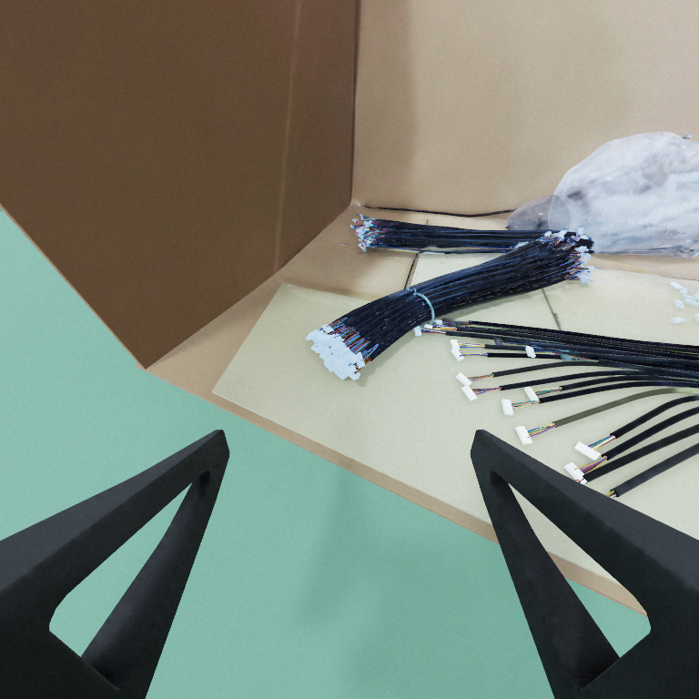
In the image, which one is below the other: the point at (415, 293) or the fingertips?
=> the fingertips
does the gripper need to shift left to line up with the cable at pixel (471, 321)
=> no
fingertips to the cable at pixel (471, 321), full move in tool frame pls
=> right 14.2 centimetres, down 2.5 centimetres and forward 20.9 centimetres
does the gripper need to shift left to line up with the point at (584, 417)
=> no
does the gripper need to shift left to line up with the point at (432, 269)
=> no
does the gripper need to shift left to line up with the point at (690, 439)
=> no
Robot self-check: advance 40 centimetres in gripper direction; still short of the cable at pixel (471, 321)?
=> no
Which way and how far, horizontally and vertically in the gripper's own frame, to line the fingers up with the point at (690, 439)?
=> right 27.4 centimetres and down 7.8 centimetres
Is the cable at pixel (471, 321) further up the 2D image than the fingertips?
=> yes
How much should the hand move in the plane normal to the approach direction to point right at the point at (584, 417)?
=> right 19.8 centimetres and down 6.8 centimetres
